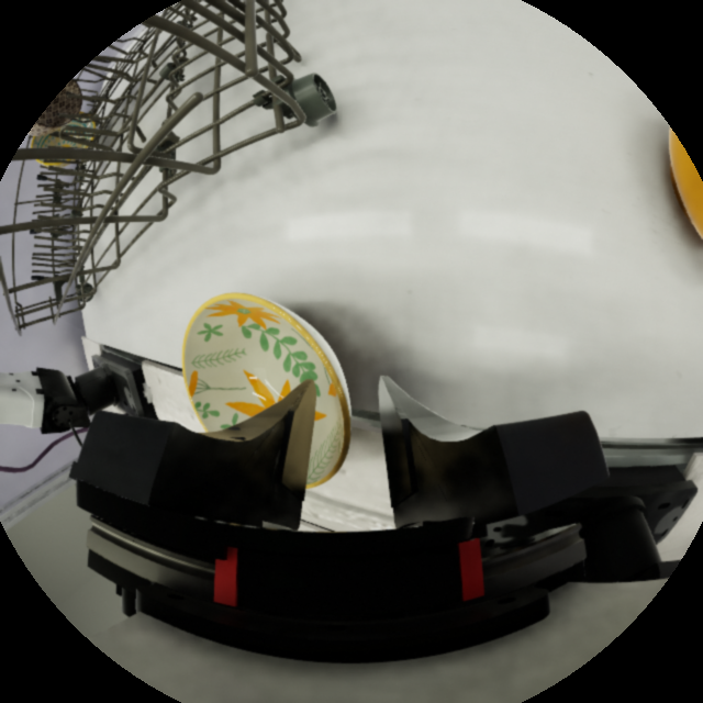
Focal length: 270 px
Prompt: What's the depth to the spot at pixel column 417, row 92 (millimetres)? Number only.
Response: 101

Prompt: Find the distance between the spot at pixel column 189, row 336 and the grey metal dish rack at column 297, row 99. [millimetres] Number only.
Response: 148

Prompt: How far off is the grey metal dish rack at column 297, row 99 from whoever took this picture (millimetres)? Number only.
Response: 92

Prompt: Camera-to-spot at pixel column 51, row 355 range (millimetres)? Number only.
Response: 332

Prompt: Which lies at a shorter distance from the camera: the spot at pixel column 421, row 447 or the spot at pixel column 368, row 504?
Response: spot at pixel column 421, row 447

